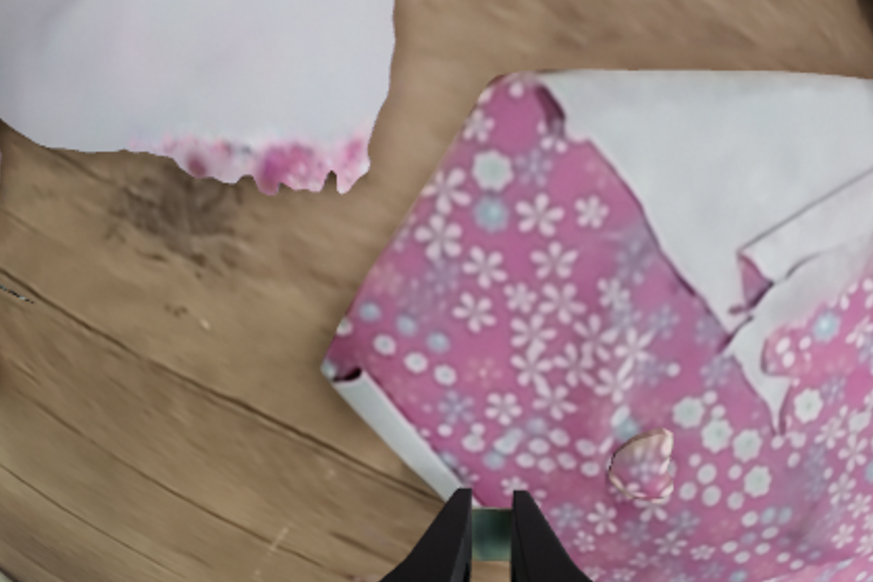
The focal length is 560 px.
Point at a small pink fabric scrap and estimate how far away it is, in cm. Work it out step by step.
Location: (643, 466)
Edges: (611, 464), (666, 464)
Size in pixels = 666 − 611 = 55 px
Real size ≈ 1.5 cm
Depth = focal length × real size ÷ size in pixels = 560 × 1.5 ÷ 55 = 15.3 cm
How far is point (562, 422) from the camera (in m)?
0.146
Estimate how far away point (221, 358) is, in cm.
13.9
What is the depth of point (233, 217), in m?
0.121
